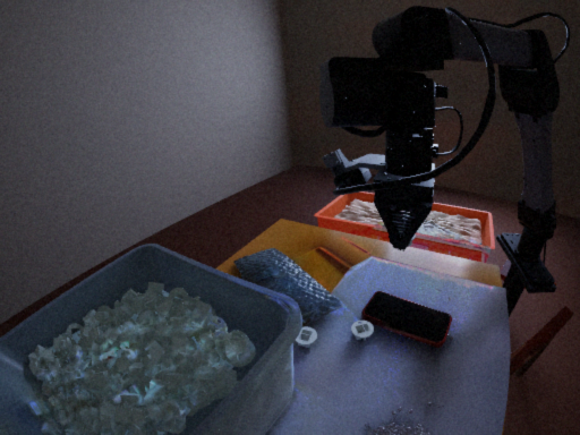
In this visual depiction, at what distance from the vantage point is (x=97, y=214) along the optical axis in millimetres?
1363

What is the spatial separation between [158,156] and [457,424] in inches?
77.03

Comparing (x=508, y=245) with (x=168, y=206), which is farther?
(x=168, y=206)

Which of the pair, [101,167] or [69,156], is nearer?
[69,156]

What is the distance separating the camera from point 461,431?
0.180 metres

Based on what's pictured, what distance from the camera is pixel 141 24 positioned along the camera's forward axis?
1214 millimetres

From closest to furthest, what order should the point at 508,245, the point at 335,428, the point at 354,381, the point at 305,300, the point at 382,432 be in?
1. the point at 382,432
2. the point at 335,428
3. the point at 354,381
4. the point at 305,300
5. the point at 508,245

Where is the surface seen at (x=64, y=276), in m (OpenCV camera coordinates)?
(-1.460, 0.384, 1.203)

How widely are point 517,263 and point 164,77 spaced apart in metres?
2.071

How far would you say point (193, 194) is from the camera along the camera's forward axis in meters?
1.960

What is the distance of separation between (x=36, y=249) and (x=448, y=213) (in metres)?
2.296

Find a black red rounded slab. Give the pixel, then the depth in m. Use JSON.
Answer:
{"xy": [431, 321], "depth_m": 0.326}

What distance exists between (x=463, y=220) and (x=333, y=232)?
2.570ft

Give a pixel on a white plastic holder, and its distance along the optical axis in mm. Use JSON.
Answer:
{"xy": [364, 325], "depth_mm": 347}

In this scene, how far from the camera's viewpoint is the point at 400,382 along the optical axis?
0.265 metres

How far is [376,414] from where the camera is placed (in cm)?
23.2

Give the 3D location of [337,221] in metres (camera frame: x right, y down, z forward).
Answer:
(0.195, 0.016, 1.067)

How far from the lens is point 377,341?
1.085ft

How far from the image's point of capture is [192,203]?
6.462 feet
